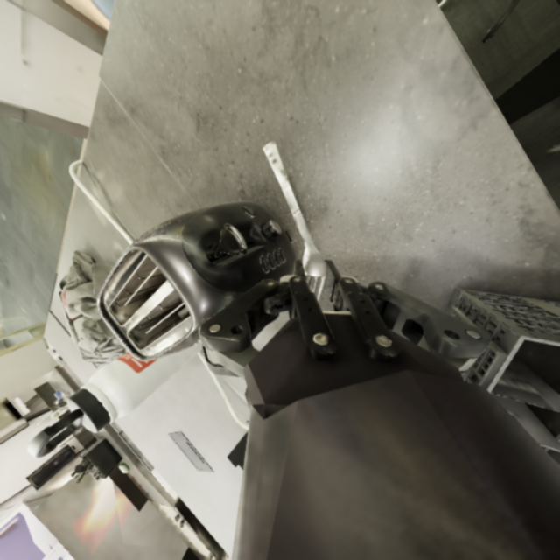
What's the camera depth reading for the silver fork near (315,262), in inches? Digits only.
6.3

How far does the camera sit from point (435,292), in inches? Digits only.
9.8

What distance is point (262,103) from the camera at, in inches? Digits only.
9.9

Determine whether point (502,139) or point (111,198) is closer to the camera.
point (502,139)

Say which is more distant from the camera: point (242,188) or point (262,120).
point (242,188)

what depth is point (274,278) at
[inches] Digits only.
9.3

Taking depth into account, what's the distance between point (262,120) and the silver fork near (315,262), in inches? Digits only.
9.5

